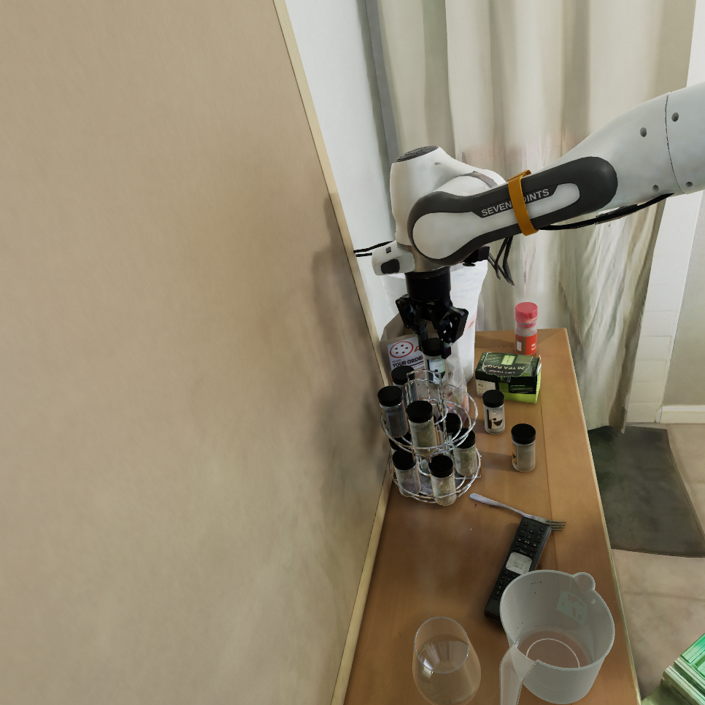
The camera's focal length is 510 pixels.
Prompt: Is the spice rack at (x=424, y=488) nearer than 0.41 m to the camera or not? Reply YES or NO.
Response: NO.

Prompt: Which one is closer up, the seasoning bottle at (x=521, y=347) or the spice bottle at (x=524, y=460)?
Response: The spice bottle.

Prompt: Find which of the clear measuring jug at (x=561, y=633) and point (x=147, y=47) lies farther from the camera.
Response: The clear measuring jug at (x=561, y=633).

Prompt: Based on this photo, what's the distance between the clear measuring jug at (x=561, y=633) and the clear drinking glass at (x=455, y=655)?
Response: About 0.161 m.

Prompt: How far from the camera would you say the clear drinking glass at (x=455, y=655) is?
Response: About 0.740 m.

Prompt: How far do you reckon the spice rack at (x=424, y=488) is from point (x=147, y=47)?
Response: About 0.841 m.

